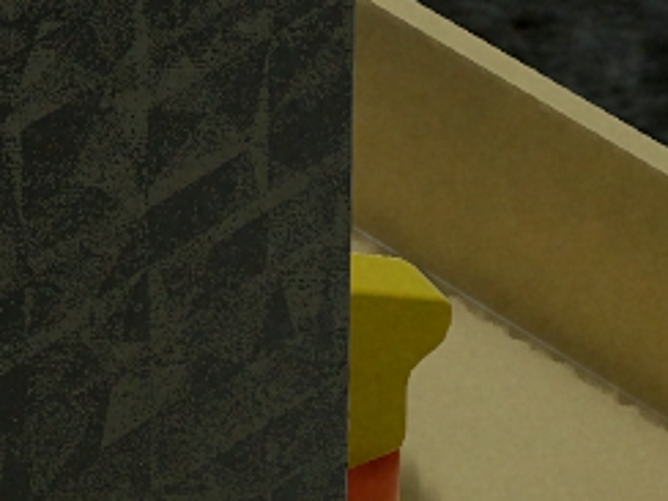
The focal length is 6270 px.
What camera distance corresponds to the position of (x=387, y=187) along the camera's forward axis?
1.662 m

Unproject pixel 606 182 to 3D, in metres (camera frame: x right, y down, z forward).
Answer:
(0.070, -0.017, 1.604)

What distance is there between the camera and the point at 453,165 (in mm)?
1642

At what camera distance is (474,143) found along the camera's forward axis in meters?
1.633

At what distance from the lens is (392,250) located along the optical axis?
1.663m

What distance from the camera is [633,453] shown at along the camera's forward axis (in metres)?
1.601

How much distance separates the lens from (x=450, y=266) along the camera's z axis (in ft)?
5.425

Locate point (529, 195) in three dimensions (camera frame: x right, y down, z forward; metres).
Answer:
(0.051, -0.014, 1.625)

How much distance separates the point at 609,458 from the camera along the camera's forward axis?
159.9 cm

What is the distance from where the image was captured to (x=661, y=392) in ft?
5.293

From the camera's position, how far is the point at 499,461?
159.8 centimetres

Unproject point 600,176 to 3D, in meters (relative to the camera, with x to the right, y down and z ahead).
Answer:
(0.068, -0.019, 1.605)
